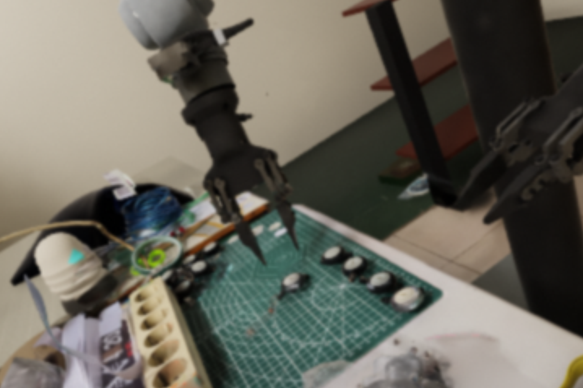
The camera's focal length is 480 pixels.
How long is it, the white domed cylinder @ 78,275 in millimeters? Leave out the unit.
127

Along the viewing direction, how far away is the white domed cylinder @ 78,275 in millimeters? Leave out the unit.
736

